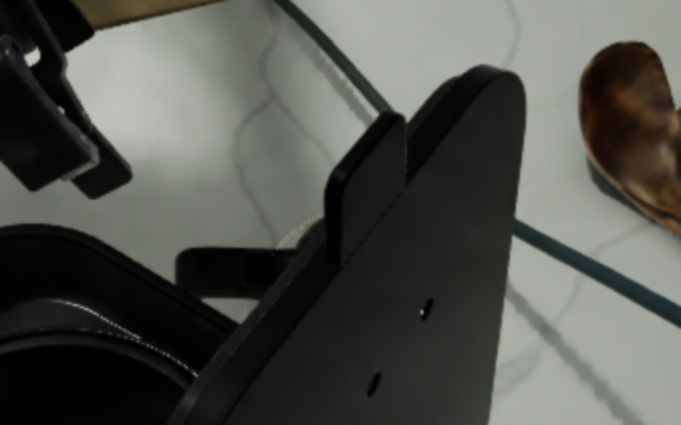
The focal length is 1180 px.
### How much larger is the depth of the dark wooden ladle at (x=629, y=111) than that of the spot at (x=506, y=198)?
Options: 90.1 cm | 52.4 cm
52.4 cm

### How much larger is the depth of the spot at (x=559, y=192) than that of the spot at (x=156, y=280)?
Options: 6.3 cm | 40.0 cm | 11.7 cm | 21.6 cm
40.0 cm

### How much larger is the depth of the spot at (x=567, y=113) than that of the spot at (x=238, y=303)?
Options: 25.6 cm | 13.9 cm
13.9 cm

